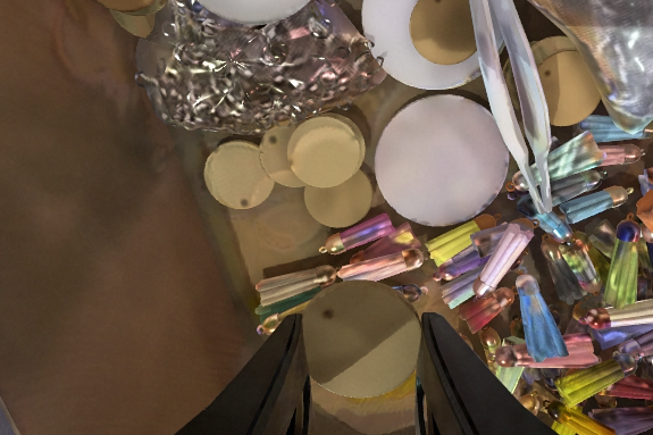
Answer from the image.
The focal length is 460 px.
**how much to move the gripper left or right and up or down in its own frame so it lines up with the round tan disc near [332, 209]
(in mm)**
9 to the left; 15 down

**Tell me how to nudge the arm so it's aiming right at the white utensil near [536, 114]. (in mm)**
60 to the right; 26 up

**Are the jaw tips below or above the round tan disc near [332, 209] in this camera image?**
Below

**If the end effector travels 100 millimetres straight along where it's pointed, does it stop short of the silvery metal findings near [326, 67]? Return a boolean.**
False

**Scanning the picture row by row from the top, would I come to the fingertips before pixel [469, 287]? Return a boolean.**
False

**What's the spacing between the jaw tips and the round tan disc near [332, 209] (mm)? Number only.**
85

